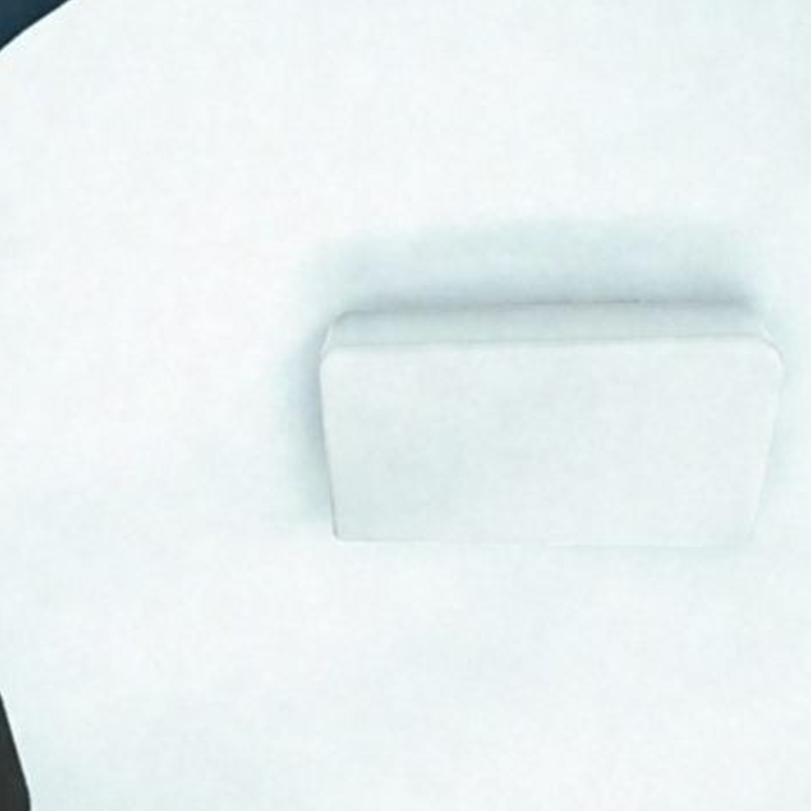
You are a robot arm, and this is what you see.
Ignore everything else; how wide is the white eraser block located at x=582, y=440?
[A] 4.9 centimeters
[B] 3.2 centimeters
[B] 3.2 centimeters
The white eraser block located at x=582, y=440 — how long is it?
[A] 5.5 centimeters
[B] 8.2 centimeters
[A] 5.5 centimeters
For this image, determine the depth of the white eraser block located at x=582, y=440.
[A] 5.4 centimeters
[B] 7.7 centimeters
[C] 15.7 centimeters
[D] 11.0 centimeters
[D] 11.0 centimeters
